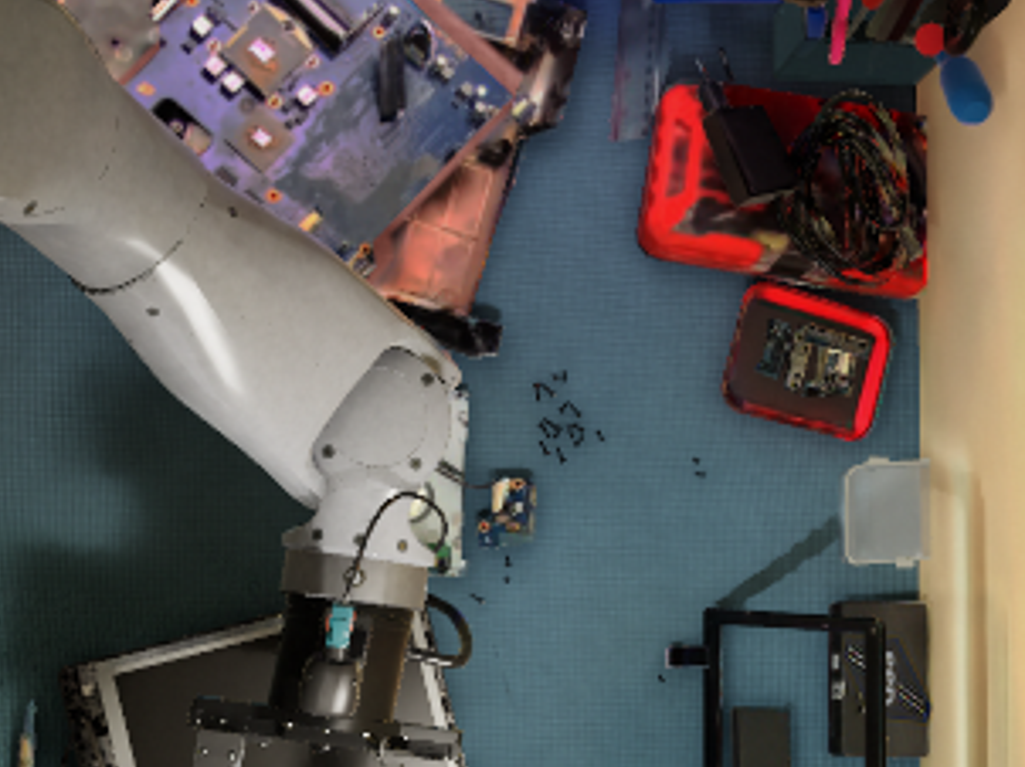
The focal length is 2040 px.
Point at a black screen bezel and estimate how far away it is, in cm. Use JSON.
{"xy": [873, 721], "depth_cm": 108.1}
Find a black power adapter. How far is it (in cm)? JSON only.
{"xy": [755, 144], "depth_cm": 125.9}
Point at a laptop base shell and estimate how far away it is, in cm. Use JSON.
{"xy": [453, 218], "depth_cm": 126.9}
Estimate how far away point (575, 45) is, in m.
1.284
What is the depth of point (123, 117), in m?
0.900
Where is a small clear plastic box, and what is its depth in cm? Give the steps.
Position in the image: (873, 527)
Opposite edges: (884, 459), (884, 562)
Size in the image = 562 − 459 = 103 px
Actual size ≈ 6.5 cm
Depth = focal length × actual size / size in the image = 2040 × 6.5 / 103 = 128.7 cm
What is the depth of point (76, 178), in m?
0.872
